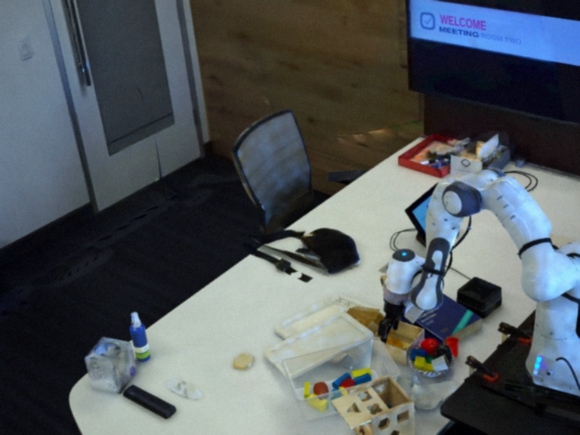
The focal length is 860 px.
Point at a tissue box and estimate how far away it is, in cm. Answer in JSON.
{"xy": [115, 366], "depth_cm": 276.0}
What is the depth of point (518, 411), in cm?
240.1
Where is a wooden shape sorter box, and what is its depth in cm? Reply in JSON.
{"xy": [374, 418], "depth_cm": 243.5}
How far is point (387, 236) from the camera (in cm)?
352.1
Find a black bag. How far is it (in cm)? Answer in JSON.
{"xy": [337, 250], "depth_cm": 338.4}
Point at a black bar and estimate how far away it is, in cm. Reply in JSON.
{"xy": [160, 408], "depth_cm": 270.8}
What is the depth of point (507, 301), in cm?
308.3
